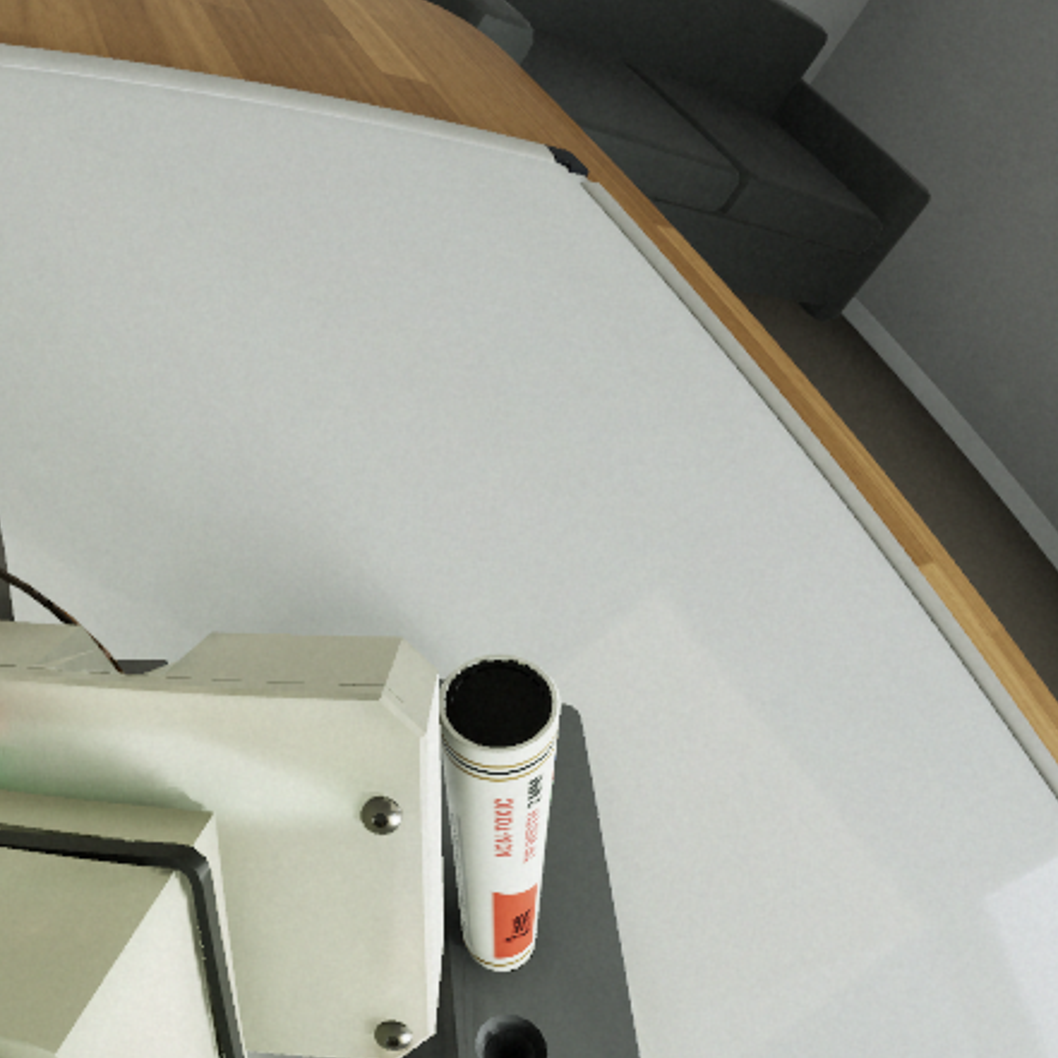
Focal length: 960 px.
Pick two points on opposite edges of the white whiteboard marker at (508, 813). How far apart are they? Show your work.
True size ≈ 1.6 cm
Edges: (449, 813), (549, 813)
Size in pixels = 549 − 449 = 100 px
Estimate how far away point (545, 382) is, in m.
0.447
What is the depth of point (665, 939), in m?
0.258
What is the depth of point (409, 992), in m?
0.092
